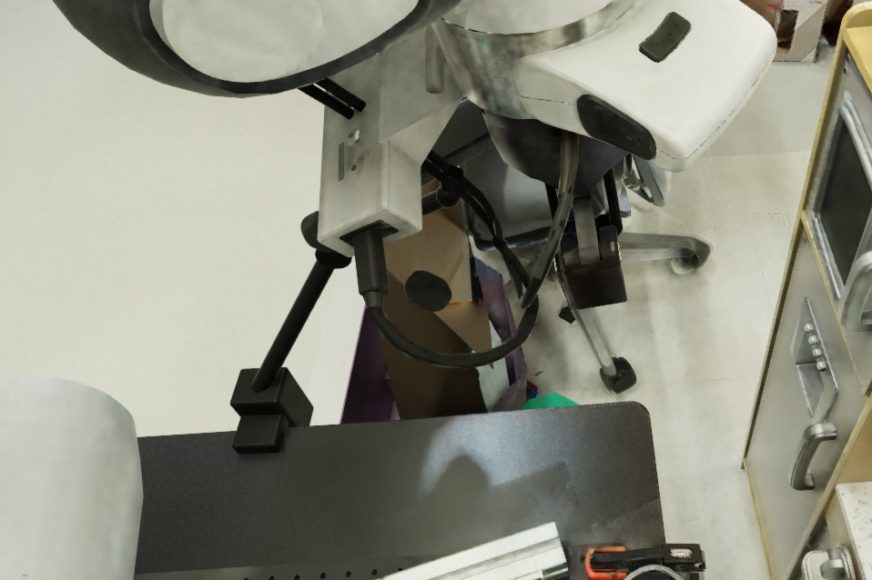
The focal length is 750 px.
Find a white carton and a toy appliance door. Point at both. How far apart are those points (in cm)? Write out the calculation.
White carton: pixel (789, 30), depth ≈ 222.0 cm
Toy appliance door: pixel (870, 257), depth ≈ 64.6 cm
Gap in the image plane ≈ 78.7 cm
Depth gap = 222.0 - 64.6 = 157.4 cm
Straight-line distance = √(gap in the image plane² + depth gap²) = √(78.7² + 157.4²) = 176.0 cm
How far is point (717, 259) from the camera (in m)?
1.833
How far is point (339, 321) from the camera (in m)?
1.823
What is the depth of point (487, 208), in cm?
34.9
